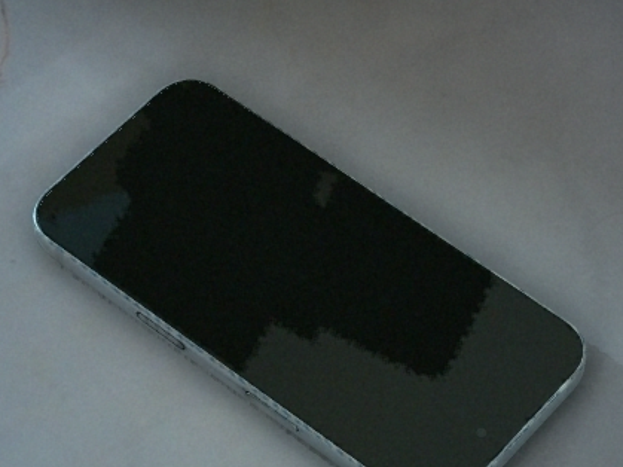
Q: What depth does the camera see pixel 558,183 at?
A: Around 743 millimetres.
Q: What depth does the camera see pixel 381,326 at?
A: Around 704 millimetres.
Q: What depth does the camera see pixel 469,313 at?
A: Around 707 millimetres.
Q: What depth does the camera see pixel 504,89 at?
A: Around 762 millimetres.
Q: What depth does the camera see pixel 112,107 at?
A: Around 757 millimetres.
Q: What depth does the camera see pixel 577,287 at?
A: Around 722 millimetres.
